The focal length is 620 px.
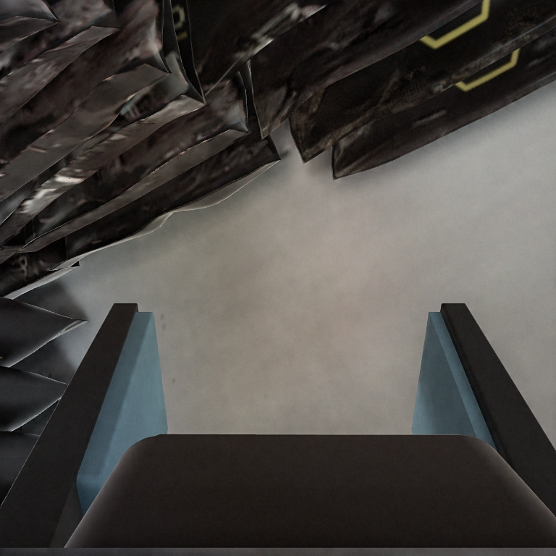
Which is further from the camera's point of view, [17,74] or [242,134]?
[242,134]

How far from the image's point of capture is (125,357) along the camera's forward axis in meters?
0.096

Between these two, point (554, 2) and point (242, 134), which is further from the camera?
point (242, 134)

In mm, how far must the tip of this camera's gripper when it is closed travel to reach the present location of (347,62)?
83

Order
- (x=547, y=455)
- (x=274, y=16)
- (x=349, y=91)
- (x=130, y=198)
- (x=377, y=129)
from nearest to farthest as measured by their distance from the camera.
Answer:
(x=547, y=455), (x=274, y=16), (x=349, y=91), (x=377, y=129), (x=130, y=198)

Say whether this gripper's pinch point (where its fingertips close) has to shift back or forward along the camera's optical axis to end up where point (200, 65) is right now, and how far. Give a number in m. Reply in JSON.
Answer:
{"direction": "forward", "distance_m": 0.040}

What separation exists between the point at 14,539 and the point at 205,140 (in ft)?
0.556

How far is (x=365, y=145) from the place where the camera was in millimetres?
212

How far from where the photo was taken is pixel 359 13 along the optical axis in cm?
15.6

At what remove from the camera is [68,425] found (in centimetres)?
8.2

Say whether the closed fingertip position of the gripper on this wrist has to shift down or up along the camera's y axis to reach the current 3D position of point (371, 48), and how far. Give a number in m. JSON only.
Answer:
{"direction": "up", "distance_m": 0.074}

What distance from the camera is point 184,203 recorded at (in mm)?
247

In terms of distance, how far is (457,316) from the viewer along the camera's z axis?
0.344 ft

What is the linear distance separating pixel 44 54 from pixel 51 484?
0.433 feet

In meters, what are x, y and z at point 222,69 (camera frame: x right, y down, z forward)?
(-0.013, -0.051, 0.150)

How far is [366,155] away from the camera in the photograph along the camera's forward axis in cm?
21.1

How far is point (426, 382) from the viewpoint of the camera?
0.110 m

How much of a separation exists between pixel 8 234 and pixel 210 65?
0.141 meters

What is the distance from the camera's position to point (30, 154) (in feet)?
0.661

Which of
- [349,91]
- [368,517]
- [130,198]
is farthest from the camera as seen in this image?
[130,198]

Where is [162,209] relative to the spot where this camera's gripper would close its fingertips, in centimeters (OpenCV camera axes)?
(-4.9, -4.6, 13.3)

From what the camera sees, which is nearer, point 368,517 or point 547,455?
point 368,517

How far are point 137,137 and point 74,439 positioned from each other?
15.4 centimetres

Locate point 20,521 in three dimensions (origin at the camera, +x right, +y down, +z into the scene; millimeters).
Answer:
(-29, 27, 69)

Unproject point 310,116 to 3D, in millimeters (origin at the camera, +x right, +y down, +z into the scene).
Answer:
(10, -51, 194)

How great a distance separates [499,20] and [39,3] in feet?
0.397

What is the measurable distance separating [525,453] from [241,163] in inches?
7.07
